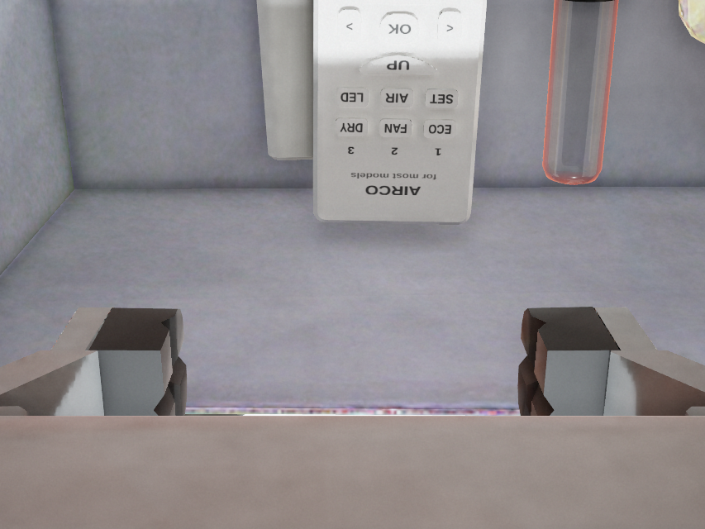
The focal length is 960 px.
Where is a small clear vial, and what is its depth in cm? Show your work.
Location: (572, 43)
Endpoints: (548, 88), (609, 93)
Apparent span = sqrt((609 - 548)**2 + (93 - 88)**2) = 61 px
Actual span ~ 1.7 cm
Distance from the camera = focal length * actual span / apparent span = 960 * 1.7 / 61 = 26.8 cm
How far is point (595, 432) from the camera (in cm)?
8.8
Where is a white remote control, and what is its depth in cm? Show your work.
Location: (422, 87)
Endpoints: (313, 112), (478, 112)
Apparent span = 478 - 313 = 165 px
Actual span ~ 4.3 cm
Distance from the camera = focal length * actual span / apparent span = 960 * 4.3 / 165 = 25.0 cm
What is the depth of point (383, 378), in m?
0.209
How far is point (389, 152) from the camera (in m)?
0.254
